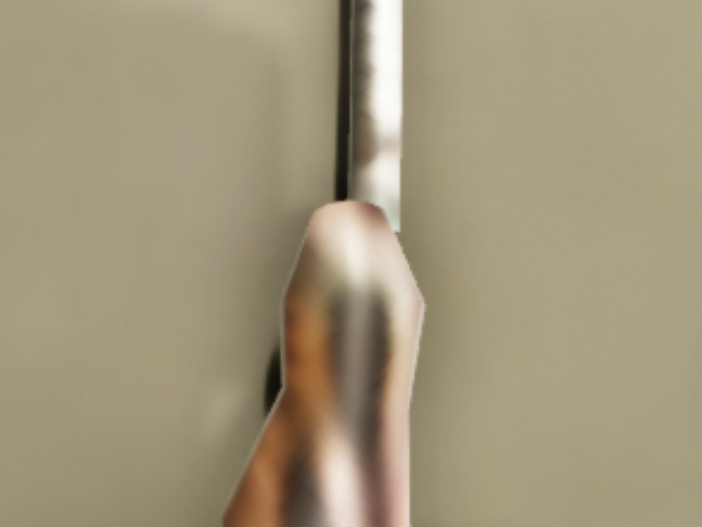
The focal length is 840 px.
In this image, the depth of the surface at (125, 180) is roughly 9.7cm.
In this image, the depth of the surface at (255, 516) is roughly 7.6cm.
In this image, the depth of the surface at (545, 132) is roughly 10.0cm.
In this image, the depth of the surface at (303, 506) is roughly 7.5cm.
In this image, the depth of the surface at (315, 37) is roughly 9.9cm.
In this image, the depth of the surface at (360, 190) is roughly 9.1cm.
